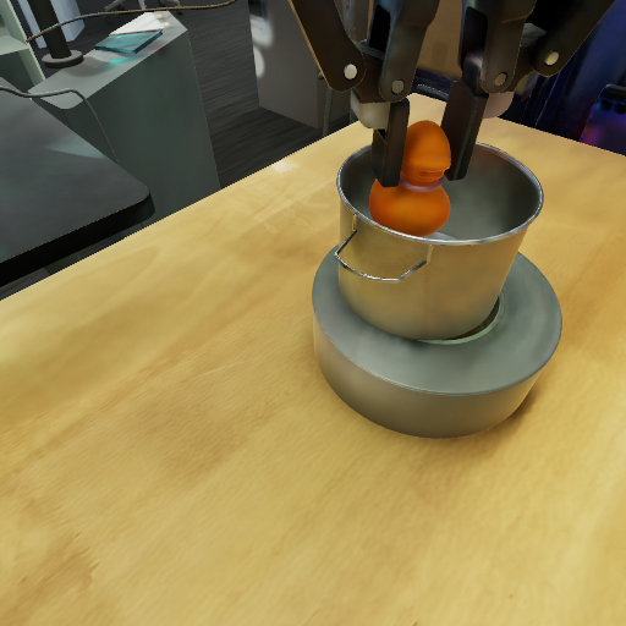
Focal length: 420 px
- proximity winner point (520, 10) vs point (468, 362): point (520, 10)
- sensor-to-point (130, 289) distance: 0.322 meters
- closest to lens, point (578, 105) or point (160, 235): point (160, 235)
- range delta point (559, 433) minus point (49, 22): -0.424 meters
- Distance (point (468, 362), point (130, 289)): 0.248 meters
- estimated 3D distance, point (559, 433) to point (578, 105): 1.408 meters
